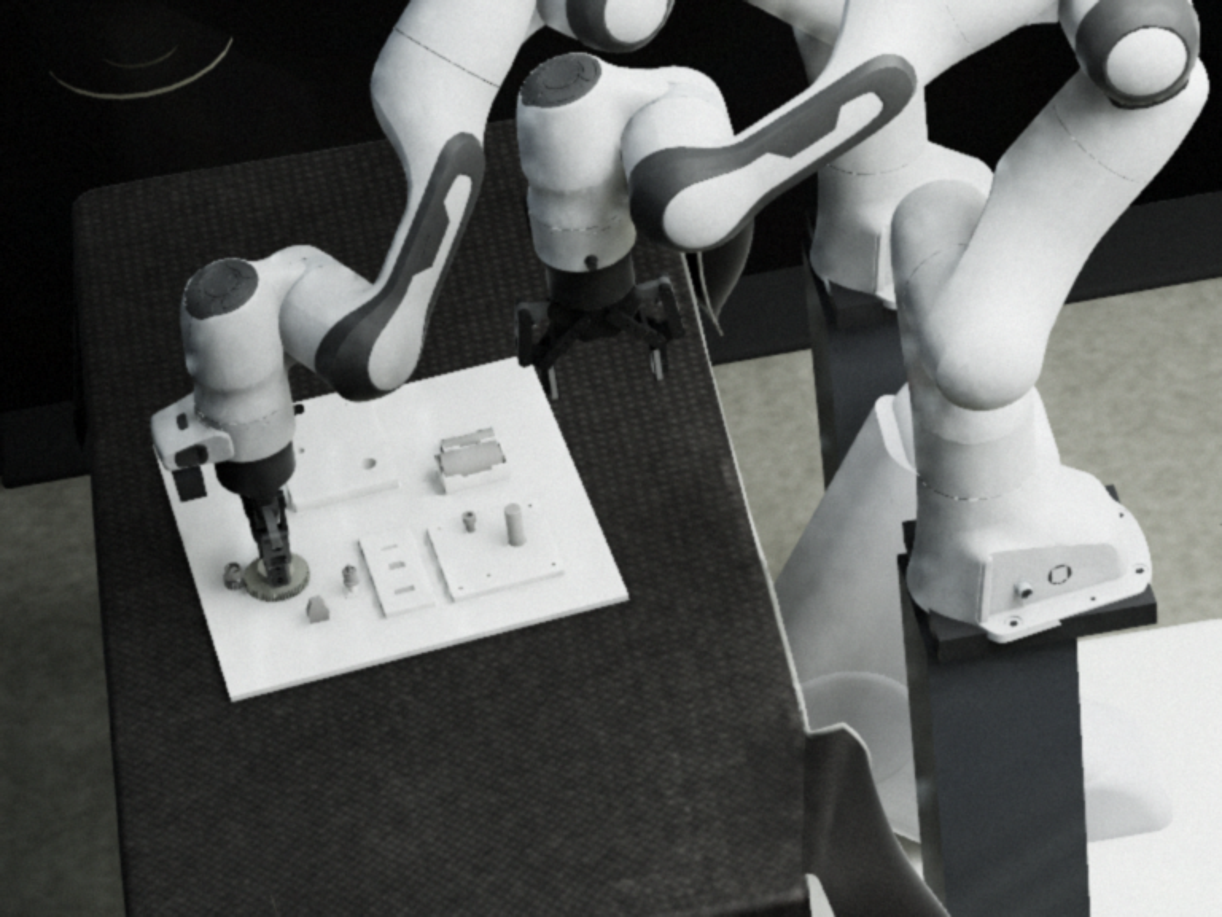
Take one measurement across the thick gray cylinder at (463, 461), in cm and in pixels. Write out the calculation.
Physical size ≈ 6.1 cm
Endpoints: (440, 467), (502, 452)
Size in the image = sqrt((502 - 440)^2 + (467 - 452)^2) = 64 px
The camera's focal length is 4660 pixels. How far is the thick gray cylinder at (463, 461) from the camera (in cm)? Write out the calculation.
Distance from the camera = focal length * physical size / size in the image = 4660 * 6.1 / 64 = 444.2 cm
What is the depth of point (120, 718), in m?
4.308
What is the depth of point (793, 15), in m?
4.398
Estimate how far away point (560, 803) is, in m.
4.164
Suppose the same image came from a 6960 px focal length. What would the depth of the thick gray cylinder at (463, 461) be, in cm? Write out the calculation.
Distance from the camera = focal length * physical size / size in the image = 6960 * 6.1 / 64 = 663.4 cm
